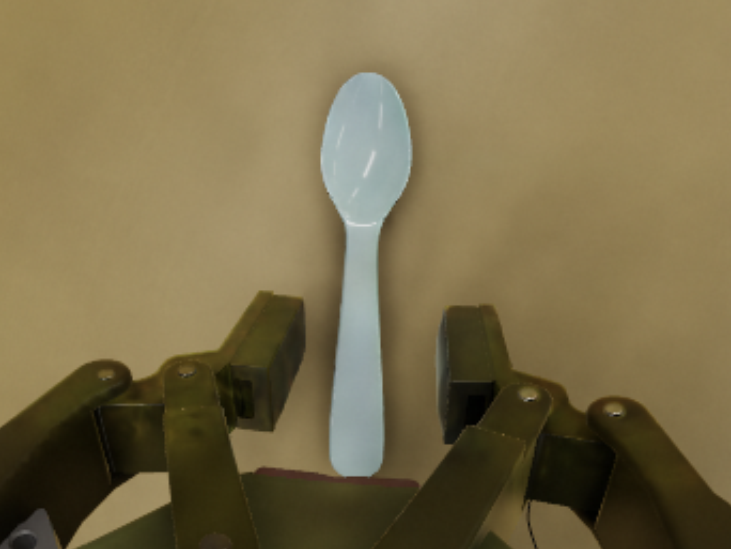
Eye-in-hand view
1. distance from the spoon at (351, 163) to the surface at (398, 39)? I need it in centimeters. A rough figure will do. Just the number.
5
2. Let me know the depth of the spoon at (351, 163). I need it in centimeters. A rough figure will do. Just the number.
21
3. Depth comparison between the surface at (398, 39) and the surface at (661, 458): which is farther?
surface at (398, 39)
